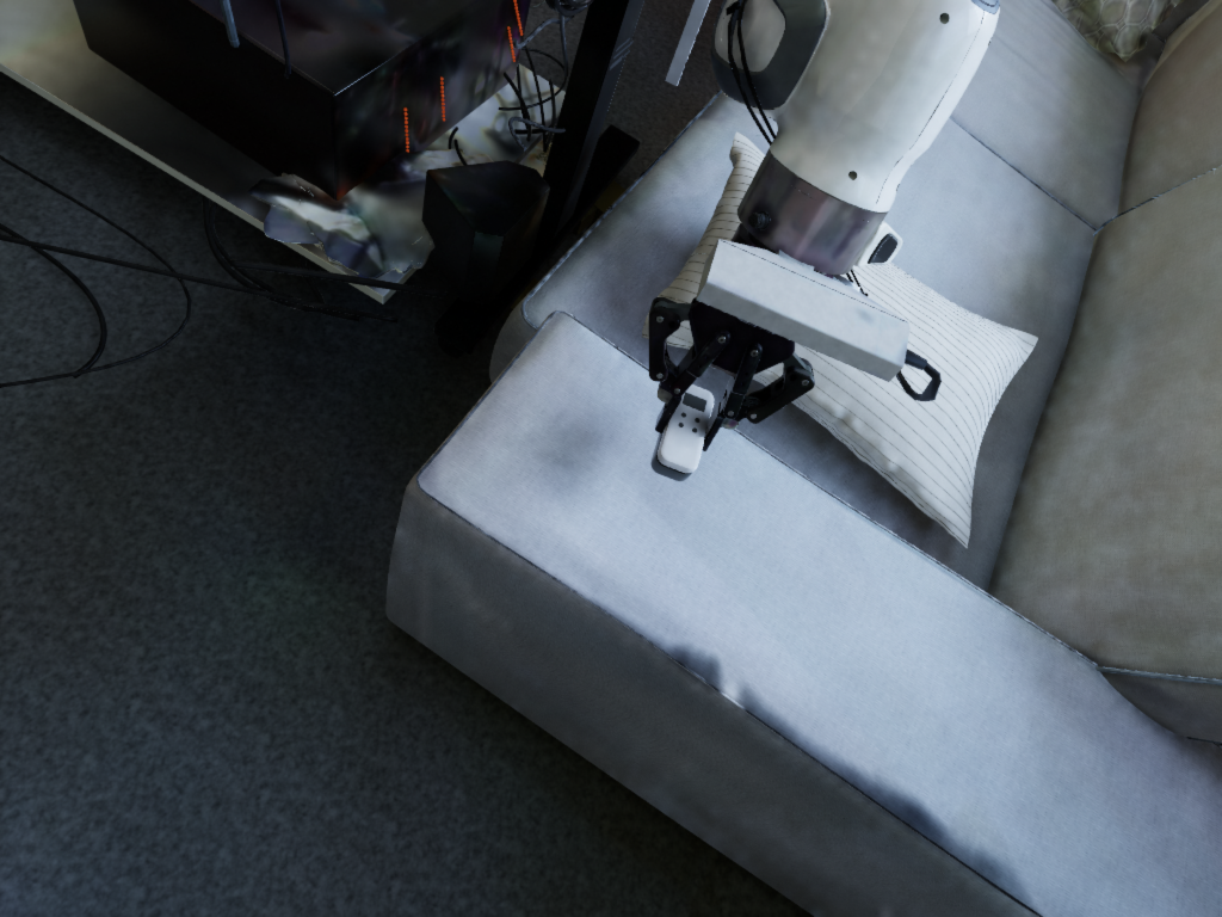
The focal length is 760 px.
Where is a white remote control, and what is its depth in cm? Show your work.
Pixel: (678, 456)
Opposite edges: (669, 478), (696, 387)
Span in pixels = √((696 − 669)² + (478 − 387)²) = 95 px
Real span ≈ 8.1 cm
Depth = focal length × real span / span in pixels = 760 × 8.1 / 95 = 64.8 cm
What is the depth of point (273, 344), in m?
1.164
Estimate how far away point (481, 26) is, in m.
1.201
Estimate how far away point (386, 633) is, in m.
1.020
